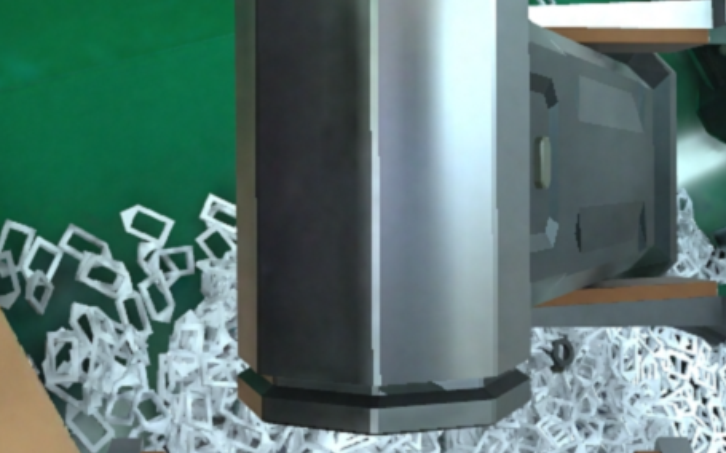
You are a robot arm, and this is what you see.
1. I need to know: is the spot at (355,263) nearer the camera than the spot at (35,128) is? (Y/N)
Y
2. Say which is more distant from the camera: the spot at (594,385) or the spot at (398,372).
The spot at (594,385)
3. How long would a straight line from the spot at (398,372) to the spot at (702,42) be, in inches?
4.9 inches
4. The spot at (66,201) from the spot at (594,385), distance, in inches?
10.1 inches
